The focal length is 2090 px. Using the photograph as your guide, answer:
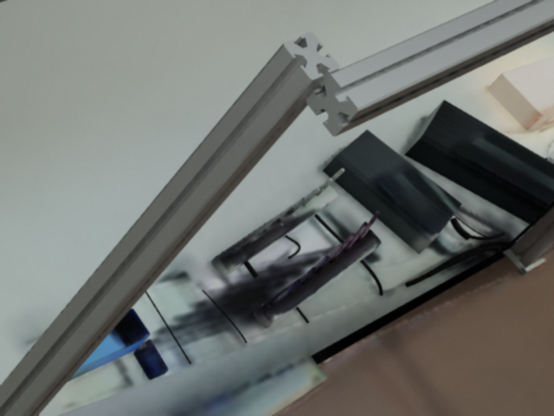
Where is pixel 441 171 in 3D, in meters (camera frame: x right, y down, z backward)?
(0.293, -0.065, -3.719)

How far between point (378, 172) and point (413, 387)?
40.5 centimetres

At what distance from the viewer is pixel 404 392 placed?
3.352 m

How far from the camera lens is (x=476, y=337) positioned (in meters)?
3.513

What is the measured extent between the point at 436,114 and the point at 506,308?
37.8 centimetres

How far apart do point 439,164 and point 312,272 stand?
518 mm

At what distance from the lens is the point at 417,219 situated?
11.644ft

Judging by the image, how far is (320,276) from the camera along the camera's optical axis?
133.30 inches

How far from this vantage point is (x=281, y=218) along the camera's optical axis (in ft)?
10.961

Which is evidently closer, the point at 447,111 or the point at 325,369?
the point at 325,369

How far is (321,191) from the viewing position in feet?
11.422

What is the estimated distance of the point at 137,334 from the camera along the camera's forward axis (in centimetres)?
309.0

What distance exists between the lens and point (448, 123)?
12.220 feet

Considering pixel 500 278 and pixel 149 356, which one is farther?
pixel 500 278

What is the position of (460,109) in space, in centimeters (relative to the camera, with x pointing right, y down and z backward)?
(33.1, -17.7, -376.7)

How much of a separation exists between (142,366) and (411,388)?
1.612 feet
